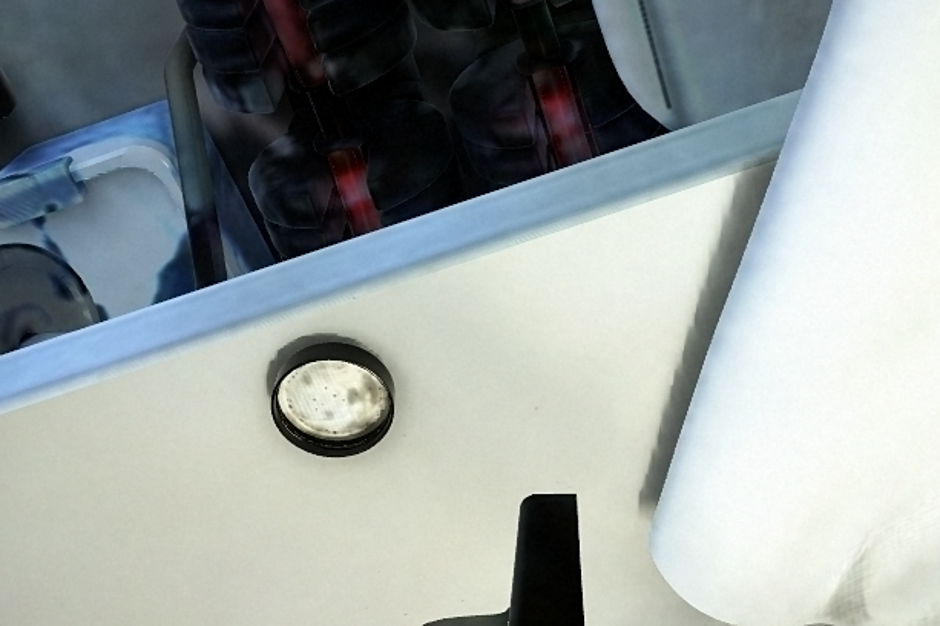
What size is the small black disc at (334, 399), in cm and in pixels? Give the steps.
True span ≈ 5.1 cm
Edges: (271, 399), (395, 399)
Apparent span = 395 - 271 = 124 px
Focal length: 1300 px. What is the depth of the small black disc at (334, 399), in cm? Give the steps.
Distance = focal length * true span / apparent span = 1300 * 5.1 / 124 = 53.5 cm
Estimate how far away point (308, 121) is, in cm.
133.0
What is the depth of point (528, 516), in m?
0.152
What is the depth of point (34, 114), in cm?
137.9
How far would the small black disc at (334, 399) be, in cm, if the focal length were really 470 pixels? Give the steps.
Distance = focal length * true span / apparent span = 470 * 5.1 / 124 = 19.3 cm
